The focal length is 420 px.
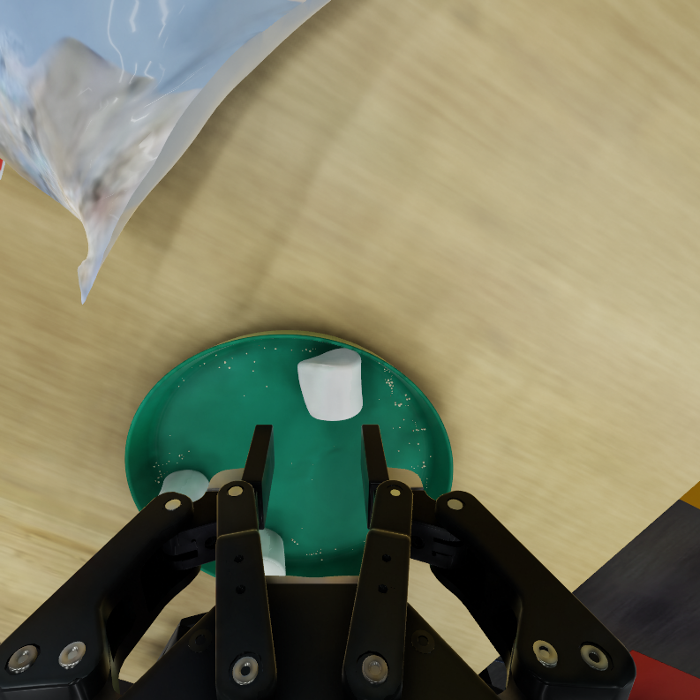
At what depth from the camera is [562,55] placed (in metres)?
0.18

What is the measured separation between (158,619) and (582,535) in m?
0.31

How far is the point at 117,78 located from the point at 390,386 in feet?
0.60

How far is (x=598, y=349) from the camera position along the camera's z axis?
9.50 inches

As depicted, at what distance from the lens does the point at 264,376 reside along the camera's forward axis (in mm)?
233

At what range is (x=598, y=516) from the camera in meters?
0.30

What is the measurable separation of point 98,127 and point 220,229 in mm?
84

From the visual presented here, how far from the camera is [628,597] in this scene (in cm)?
153.1

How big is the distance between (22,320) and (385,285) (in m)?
0.19

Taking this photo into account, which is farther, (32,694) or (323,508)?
(323,508)

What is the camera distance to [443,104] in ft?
0.60

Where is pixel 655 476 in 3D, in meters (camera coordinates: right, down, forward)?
(0.190, 0.078, 0.283)

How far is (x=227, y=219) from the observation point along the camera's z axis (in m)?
0.20

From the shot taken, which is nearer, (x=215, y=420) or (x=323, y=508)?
(x=215, y=420)

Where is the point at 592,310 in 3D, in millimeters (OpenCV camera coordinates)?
(126, -22, 231)

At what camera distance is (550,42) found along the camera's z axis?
0.577 feet

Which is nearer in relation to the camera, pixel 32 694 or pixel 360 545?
pixel 32 694
